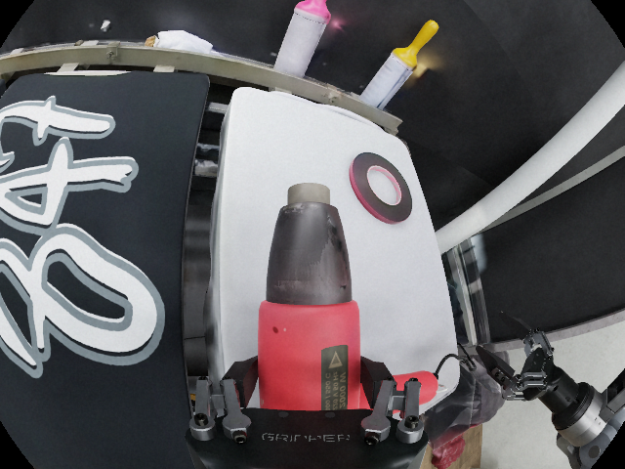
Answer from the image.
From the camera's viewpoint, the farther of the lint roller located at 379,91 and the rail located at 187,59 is the lint roller.
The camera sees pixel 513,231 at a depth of 73 cm.
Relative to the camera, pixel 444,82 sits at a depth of 55 cm.
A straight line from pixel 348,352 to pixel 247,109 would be 37 cm long.
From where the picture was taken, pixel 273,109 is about 38 cm away.
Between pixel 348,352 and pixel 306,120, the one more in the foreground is pixel 348,352.
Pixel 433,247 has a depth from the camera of 45 cm.
